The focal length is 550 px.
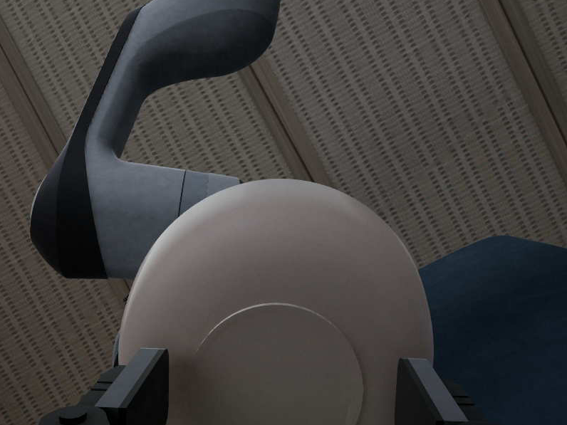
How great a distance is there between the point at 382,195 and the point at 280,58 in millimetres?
379

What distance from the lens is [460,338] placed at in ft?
1.863

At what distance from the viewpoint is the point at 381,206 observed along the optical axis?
4.035 feet

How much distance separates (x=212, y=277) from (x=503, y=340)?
44.1cm

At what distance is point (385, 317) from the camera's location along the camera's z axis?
0.520 feet

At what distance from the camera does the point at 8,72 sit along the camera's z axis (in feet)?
4.167

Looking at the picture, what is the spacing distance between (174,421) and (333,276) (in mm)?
63

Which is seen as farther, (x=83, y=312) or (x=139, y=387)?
(x=83, y=312)

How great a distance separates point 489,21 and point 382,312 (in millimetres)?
1170

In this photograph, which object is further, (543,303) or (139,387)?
(543,303)

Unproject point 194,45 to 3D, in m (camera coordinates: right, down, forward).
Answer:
(-0.081, -0.151, 0.496)

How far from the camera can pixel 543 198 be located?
1.203 meters

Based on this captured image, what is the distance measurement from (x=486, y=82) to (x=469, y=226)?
314 millimetres

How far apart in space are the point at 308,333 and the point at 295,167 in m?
1.089

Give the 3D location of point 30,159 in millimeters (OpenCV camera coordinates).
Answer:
(-591, -125, 1280)

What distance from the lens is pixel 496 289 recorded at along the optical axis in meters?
0.642

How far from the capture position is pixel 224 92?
1.233m

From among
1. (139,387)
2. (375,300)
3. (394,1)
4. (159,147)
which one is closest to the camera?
(139,387)

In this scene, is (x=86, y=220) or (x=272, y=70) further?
(x=272, y=70)

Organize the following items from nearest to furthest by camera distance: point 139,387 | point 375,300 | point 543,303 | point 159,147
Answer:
point 139,387 → point 375,300 → point 543,303 → point 159,147

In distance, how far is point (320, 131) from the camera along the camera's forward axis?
1.223m

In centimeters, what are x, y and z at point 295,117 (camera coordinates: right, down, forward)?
(2.6, -21.3, 122.1)

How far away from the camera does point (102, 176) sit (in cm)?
41.4
